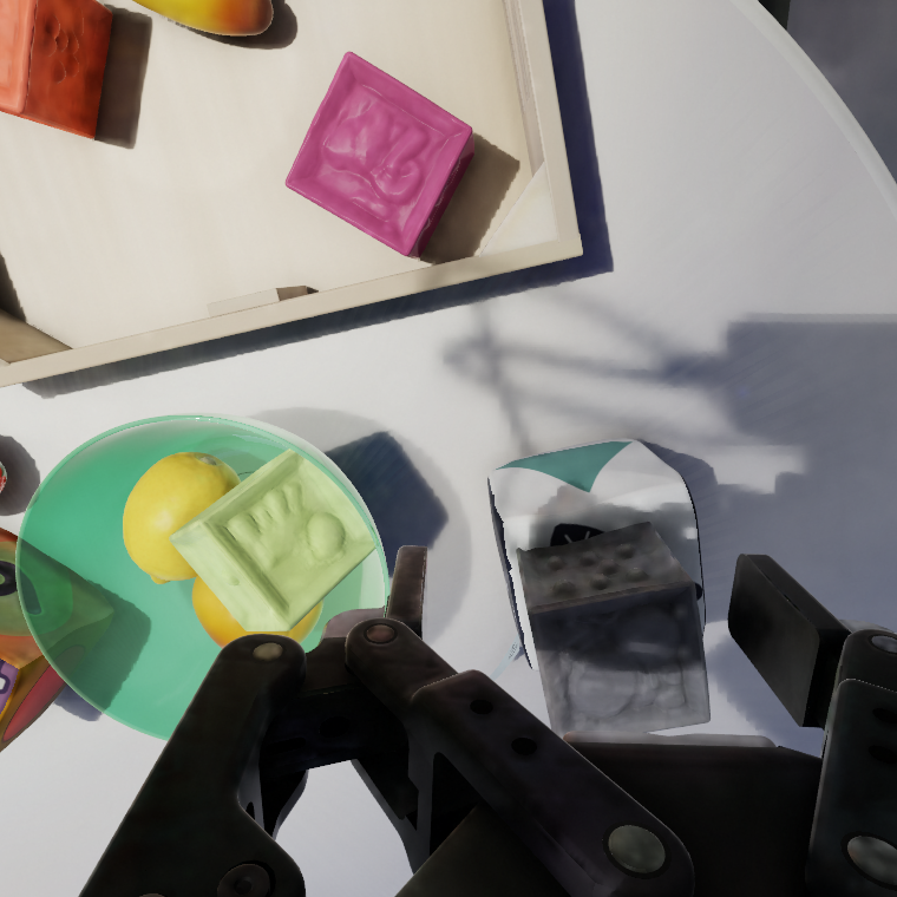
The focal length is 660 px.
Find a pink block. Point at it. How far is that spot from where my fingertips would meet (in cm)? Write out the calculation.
Where the fingertips would meet: at (574, 571), depth ≈ 17.0 cm
Pink block: at (411, 155), depth ≈ 25.0 cm
Forward = object depth − fingertip depth = 25.0 − 17.0 = 8.0 cm
Right of the fingertips ≈ -4.6 cm
Down from the fingertips ≈ -14.3 cm
Distance = √(forward² + right² + down²) = √(8.0² + (-4.6)² + (-14.3)²) = 17.0 cm
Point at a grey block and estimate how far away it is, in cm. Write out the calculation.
Location: (594, 596)
Edge pixels: (534, 649), (699, 618)
Size in pixels = √((699 − 534)² + (649 − 618)²) = 168 px
True size ≈ 5.4 cm
Distance from the camera = focal length × true size ÷ size in pixels = 660 × 5.4 ÷ 168 = 21.2 cm
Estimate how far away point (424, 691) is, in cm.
9.4
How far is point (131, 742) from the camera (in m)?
0.391
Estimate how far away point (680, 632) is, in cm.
21.8
